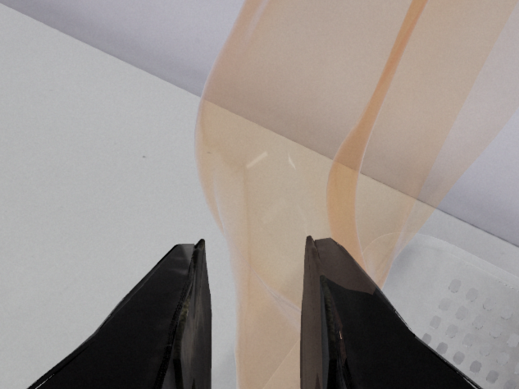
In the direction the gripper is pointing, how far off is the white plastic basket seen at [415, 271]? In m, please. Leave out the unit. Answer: 0.257
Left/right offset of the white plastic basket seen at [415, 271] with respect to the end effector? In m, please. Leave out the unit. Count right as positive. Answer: +0.096
